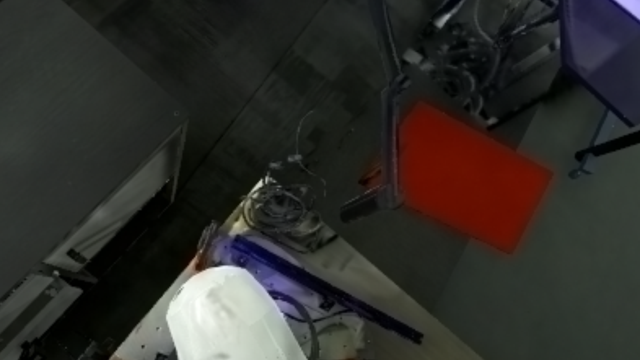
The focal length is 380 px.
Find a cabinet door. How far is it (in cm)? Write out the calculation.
Location: (83, 238)
Edge pixels: (59, 266), (179, 147)
Span in the image = sqrt((179 - 59)^2 + (266 - 147)^2) = 169 px
Real span: about 37.4 cm
Depth = focal length * real span / span in the image = 380 * 37.4 / 169 = 84.1 cm
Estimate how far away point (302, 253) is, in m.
0.813
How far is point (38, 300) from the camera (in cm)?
94.0
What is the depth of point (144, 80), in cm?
77.0
